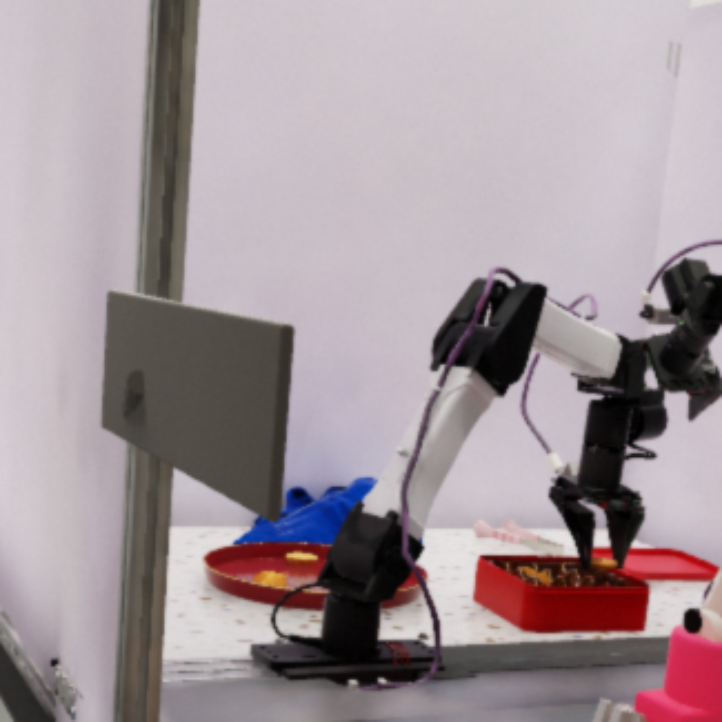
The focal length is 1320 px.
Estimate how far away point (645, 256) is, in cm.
244.3
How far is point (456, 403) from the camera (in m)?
1.44
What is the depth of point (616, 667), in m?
1.52
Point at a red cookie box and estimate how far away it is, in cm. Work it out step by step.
Location: (518, 603)
Opposite edges: (473, 594), (650, 594)
Size in the image = 650 - 473 = 177 px
Actual size ≈ 24.1 cm
Distance = focal length · actual size / size in the image = 1320 · 24.1 / 177 = 179.7 cm
